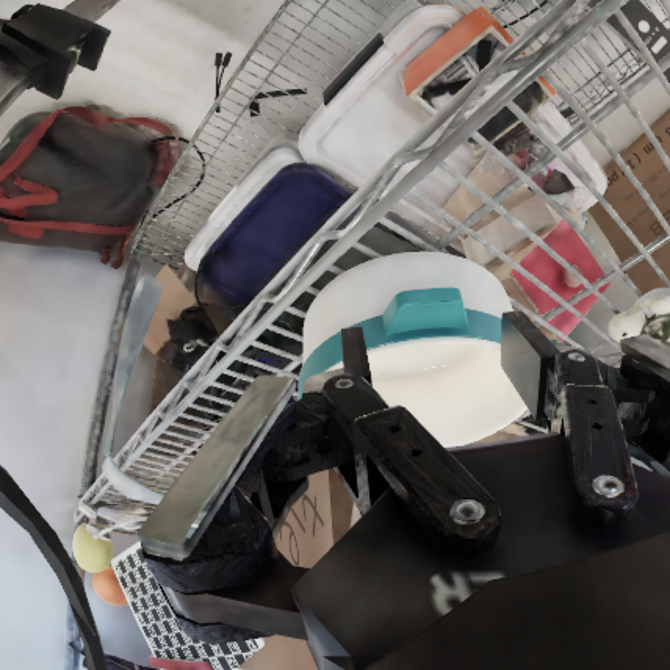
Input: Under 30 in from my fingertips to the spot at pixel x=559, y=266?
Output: yes
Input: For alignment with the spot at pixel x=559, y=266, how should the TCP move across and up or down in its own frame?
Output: 9.3 in to the right / 2.6 in down
